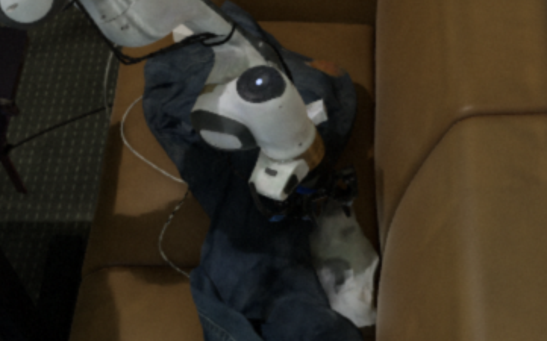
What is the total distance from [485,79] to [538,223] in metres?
0.235

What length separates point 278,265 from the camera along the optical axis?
1.639 metres

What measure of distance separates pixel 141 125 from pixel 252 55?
446mm

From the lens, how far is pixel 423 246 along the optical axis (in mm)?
1342

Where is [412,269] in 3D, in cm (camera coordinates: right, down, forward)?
(18.2, 12.9, 135.8)

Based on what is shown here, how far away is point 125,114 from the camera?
6.306ft

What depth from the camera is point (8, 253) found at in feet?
7.624

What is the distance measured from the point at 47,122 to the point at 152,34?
1236 mm

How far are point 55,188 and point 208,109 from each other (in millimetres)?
1024

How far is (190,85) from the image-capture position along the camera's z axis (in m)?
1.903

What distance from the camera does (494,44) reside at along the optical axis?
1427 mm

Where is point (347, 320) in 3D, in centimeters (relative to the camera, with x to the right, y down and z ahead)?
(11.2, 22.9, 156.7)

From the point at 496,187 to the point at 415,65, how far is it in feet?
1.027

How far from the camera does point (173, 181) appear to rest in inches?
72.16

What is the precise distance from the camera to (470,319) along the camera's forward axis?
3.933 feet

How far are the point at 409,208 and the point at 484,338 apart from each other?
0.295m

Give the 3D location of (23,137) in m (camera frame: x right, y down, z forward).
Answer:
(-0.633, -0.085, 2.532)

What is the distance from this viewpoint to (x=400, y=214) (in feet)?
4.840
